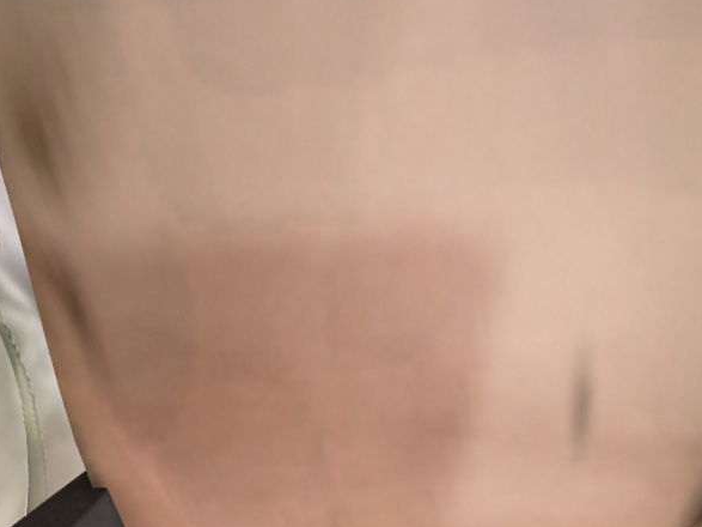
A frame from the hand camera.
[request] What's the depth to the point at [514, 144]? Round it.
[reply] approximately 7 centimetres
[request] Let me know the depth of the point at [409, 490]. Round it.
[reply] approximately 10 centimetres
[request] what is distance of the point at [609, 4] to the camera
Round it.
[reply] approximately 6 centimetres
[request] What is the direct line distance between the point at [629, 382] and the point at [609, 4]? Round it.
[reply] approximately 4 centimetres
